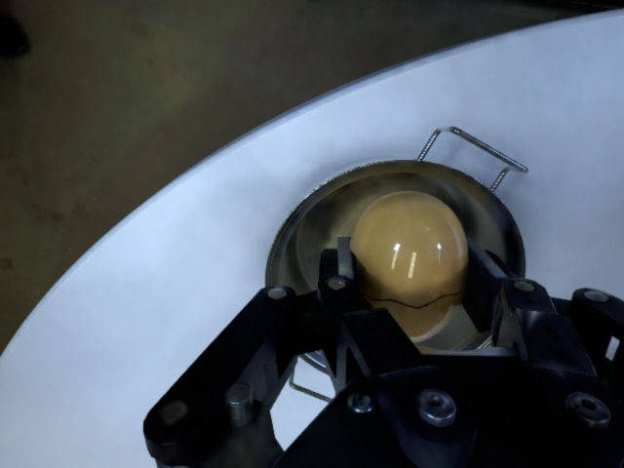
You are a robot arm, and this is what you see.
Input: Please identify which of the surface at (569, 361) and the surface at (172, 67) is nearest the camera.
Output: the surface at (569, 361)
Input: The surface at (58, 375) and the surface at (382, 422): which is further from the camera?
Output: the surface at (58, 375)
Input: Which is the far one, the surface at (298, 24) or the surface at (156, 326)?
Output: the surface at (298, 24)
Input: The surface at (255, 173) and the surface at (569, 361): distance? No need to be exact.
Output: roughly 13 cm
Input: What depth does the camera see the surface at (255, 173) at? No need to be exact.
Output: roughly 18 cm
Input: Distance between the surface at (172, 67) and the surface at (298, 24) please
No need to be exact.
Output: roughly 28 cm
